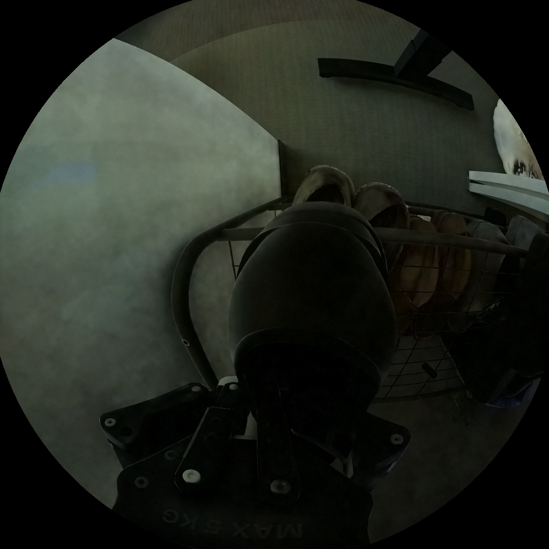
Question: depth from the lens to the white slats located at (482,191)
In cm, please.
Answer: Maybe 35.8 cm.

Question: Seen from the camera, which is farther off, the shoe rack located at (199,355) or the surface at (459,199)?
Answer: The surface at (459,199) is farther.

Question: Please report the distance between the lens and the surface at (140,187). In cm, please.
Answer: That's 10.2 cm.

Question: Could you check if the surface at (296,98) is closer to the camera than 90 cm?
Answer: Yes.

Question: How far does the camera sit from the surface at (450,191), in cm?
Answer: It's 47.4 cm away.

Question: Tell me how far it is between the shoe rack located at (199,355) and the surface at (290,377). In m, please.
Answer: Close to 0.083 m.

